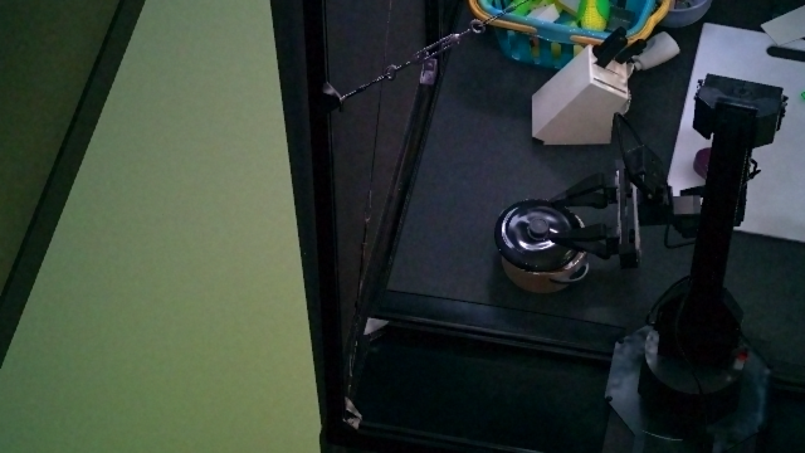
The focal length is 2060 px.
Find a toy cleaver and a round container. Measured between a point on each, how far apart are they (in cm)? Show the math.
Toy cleaver: at (785, 25), depth ~ 299.7 cm
Round container: at (515, 273), depth ~ 271.4 cm
Difference in the image plane ~ 54.0 cm
Depth difference = 299.7 - 271.4 = 28.3 cm
Distance = sqrt(difference in the image plane**2 + depth difference**2) = sqrt(54.0**2 + 28.3**2) = 61.0 cm
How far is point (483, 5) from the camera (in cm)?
287.5
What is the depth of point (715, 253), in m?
2.428
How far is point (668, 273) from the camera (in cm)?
275.1
